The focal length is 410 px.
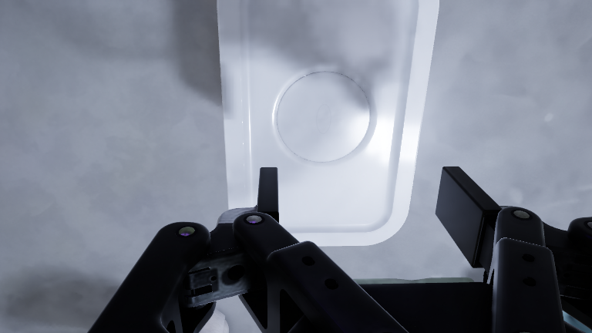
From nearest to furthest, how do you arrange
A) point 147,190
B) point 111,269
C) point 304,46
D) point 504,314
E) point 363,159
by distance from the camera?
point 504,314
point 304,46
point 363,159
point 147,190
point 111,269

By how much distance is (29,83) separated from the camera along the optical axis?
360 mm

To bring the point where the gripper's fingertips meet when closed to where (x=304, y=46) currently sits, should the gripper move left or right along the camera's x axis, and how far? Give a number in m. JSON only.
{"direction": "left", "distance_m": 0.022}

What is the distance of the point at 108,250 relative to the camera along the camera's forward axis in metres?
0.435

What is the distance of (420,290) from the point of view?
0.094m

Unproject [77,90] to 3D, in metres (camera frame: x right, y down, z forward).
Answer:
(-0.193, -0.067, 0.365)

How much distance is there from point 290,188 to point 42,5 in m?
0.268

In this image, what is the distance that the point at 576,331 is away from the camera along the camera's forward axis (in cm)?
8.4

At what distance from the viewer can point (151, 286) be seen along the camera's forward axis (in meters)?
0.092

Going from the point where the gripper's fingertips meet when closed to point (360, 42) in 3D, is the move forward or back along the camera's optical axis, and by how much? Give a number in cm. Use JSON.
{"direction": "forward", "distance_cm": 3.2}

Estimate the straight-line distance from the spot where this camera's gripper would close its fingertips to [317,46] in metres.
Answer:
0.074

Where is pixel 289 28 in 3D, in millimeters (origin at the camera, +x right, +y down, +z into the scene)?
(-3, -66, 199)

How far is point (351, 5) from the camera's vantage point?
0.642 feet

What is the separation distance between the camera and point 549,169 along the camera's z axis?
0.419m

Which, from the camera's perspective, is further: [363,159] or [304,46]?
[363,159]

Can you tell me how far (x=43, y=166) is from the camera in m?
0.392

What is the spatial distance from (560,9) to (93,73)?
16.00 inches

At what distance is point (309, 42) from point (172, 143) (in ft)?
0.746

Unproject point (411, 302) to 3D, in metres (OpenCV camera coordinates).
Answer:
(0.025, 0.030, 0.091)

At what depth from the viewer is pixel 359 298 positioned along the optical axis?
0.082 m

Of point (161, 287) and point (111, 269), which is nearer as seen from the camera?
point (161, 287)

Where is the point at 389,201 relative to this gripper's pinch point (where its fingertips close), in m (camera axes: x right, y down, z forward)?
(0.029, 0.014, 0.069)

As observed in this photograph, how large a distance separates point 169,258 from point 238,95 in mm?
122

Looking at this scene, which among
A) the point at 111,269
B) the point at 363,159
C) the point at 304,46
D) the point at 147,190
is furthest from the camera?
the point at 111,269

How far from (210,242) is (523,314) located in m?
0.077

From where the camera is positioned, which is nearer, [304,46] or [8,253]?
[304,46]

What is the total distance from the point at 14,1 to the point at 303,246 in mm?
361
